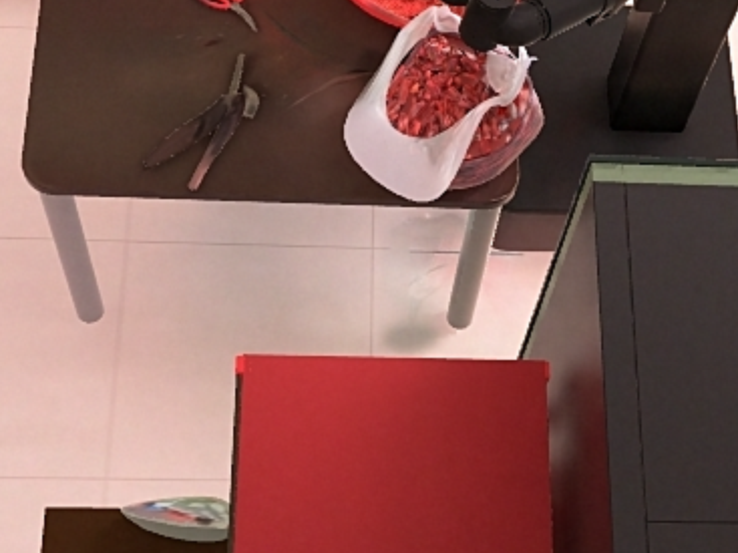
For this image, determine the depth of the glass display cabinet seen at column 724, row 499.
Options: 1.91m | 2.68m
1.91m
depth from camera for point column 652, row 236
Options: 4.98m | 2.05m | 3.20m
2.05m
Could you tell me how far apart point column 564, row 445 and point column 531, row 364 really are?
Options: 0.06m | 0.26m | 0.12m
0.12m
